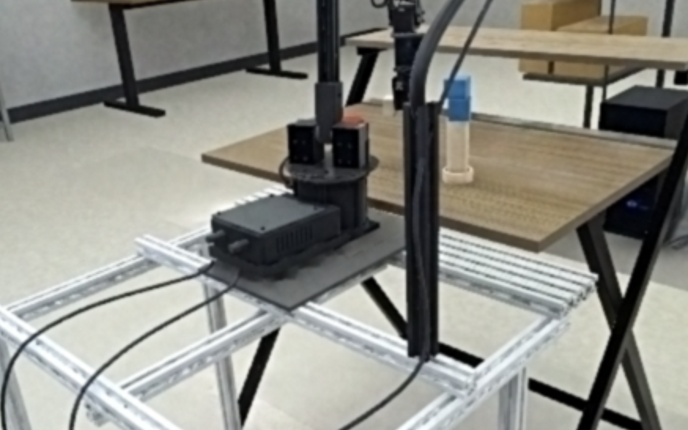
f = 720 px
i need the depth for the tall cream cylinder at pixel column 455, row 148 1.02m.
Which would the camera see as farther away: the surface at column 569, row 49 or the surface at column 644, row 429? The surface at column 644, row 429.
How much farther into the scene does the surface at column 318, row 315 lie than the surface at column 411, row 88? 0.17m.
